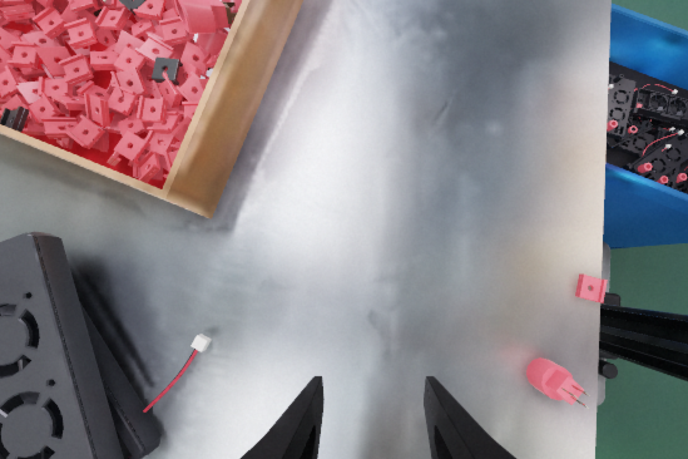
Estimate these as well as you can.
> Could you estimate how far the red clip at column 75, row 26 is from the fingertips of the gripper in cm? Answer in JSON.
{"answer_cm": 26.2}
> Please estimate the fingertips' distance from the red electrical connector at column 562, row 381. [cm] Answer in JSON.
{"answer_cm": 9.8}
> Find the gripper displacement, left-right and up-down in the camera view, that aligns it with pixel column 567, row 250. [cm] Answer in JSON. Count right and up as positive.
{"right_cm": 11.7, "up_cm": 3.2}
